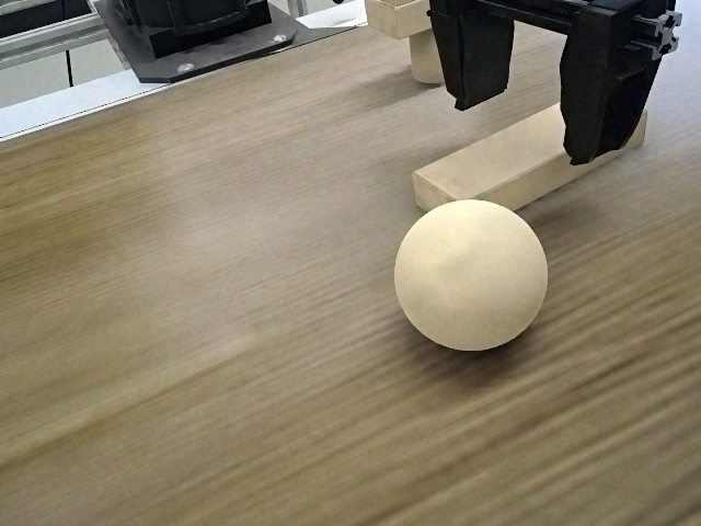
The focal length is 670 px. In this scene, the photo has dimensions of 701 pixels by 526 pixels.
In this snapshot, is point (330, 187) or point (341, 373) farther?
point (330, 187)

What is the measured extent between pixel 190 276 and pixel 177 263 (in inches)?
0.43

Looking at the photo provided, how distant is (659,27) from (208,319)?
0.520ft

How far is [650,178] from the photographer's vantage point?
9.61 inches

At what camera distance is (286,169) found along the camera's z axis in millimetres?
292

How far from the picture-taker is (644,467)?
0.15 m

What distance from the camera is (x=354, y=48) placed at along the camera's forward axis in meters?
0.39

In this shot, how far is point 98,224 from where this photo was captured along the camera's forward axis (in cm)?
28.0

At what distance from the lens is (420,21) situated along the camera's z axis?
308 millimetres

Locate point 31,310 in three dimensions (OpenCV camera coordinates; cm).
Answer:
(-11.4, 1.7, 24.0)

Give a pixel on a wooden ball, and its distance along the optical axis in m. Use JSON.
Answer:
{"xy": [451, 251], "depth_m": 0.167}

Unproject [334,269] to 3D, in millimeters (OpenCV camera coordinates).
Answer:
(-5, 2, 231)

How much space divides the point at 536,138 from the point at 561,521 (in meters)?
0.15

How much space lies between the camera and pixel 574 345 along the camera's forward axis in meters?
0.19

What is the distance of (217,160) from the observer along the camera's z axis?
308 mm

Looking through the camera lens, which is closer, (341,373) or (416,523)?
(416,523)

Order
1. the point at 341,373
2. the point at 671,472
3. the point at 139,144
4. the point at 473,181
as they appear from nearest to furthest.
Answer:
the point at 671,472
the point at 341,373
the point at 473,181
the point at 139,144

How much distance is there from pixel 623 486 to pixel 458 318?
0.05 metres
